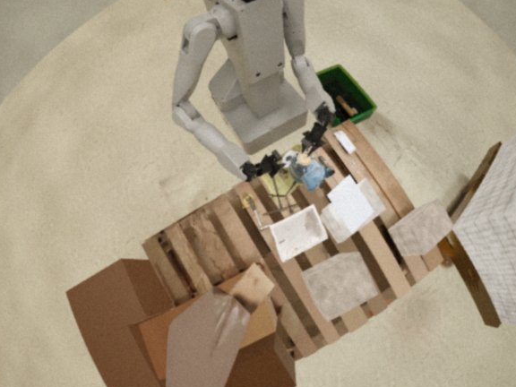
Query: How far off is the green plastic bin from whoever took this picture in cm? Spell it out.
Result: One hundred fifty-one centimetres.
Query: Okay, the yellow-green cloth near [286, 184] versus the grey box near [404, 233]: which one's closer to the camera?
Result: The grey box.
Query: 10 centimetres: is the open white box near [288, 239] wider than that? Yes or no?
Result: Yes.
